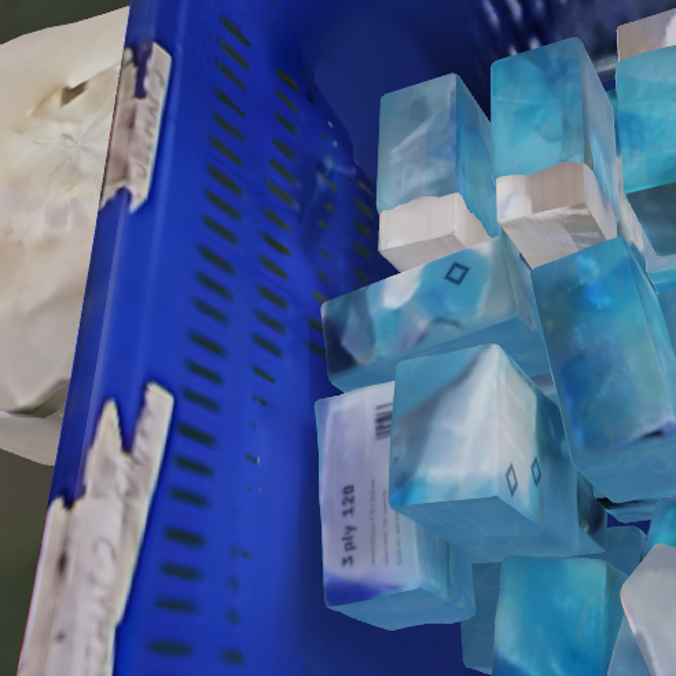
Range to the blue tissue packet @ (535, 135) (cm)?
66.4 cm
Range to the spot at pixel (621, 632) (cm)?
51.3 cm
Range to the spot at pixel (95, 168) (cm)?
122.0 cm
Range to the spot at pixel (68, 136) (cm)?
127.3 cm
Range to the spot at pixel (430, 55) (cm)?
78.0 cm
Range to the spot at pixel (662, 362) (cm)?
56.7 cm
